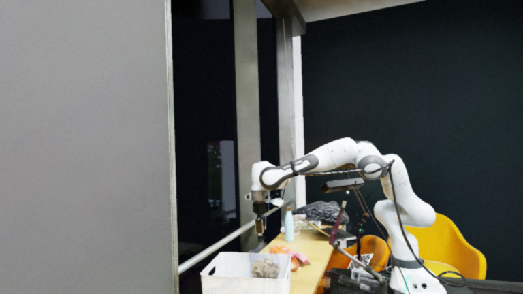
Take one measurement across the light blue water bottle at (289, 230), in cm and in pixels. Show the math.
Actual size ≈ 22.9 cm
Edge pixels: (289, 210), (289, 242)
Size in pixels = 242 - 210 = 32 px
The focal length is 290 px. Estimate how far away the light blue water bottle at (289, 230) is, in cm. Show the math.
Depth = focal length · actual size / size in pixels = 290 · 22.9 / 32 = 207.5 cm
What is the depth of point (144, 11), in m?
1.111
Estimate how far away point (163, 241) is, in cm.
117.2
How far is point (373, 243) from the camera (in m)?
2.089
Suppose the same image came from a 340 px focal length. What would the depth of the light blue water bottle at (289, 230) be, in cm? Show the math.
Depth = focal length · actual size / size in pixels = 340 · 22.9 / 32 = 243.3 cm
